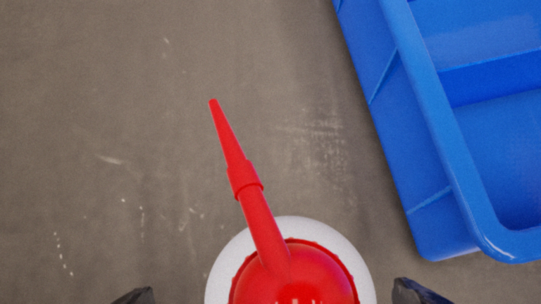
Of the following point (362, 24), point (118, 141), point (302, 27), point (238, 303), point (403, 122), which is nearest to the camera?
point (238, 303)

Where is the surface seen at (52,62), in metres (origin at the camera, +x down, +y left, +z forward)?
(-0.062, 0.149, 0.282)

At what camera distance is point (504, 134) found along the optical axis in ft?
0.81

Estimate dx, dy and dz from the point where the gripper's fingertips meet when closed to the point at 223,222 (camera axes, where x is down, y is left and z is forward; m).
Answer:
(0.000, 0.028, 0.107)

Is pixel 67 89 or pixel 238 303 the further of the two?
pixel 67 89

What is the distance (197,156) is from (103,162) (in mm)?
59

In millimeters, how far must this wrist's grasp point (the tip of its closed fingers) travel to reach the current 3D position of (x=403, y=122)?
119

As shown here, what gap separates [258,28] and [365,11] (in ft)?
0.27

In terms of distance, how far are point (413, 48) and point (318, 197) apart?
10.4cm

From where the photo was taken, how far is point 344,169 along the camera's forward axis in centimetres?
25.2

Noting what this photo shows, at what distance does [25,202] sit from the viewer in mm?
250

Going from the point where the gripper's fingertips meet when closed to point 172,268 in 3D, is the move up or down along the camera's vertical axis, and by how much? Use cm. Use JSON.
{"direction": "down", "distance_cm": 2.5}

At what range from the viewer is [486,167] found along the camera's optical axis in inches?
9.51

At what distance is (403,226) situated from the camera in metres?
0.24

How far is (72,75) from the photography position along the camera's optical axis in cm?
27.8

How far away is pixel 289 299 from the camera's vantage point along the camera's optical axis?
87 millimetres

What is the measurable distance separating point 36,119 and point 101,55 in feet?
0.20

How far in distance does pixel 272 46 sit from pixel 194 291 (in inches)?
6.49

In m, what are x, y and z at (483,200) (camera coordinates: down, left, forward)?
(0.019, -0.082, 0.157)

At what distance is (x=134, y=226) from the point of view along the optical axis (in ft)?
0.80

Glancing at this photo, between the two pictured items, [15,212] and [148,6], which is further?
[148,6]

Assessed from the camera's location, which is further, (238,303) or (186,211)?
(186,211)

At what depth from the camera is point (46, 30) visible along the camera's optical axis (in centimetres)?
29.0

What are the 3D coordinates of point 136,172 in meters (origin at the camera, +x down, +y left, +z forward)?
(0.013, 0.083, 0.255)

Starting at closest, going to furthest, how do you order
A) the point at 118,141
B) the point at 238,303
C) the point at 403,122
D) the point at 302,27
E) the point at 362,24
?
the point at 238,303 → the point at 403,122 → the point at 362,24 → the point at 118,141 → the point at 302,27

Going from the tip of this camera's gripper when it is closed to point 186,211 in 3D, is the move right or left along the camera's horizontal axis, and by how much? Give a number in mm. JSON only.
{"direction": "left", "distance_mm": 51}

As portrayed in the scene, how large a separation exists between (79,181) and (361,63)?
0.620 ft
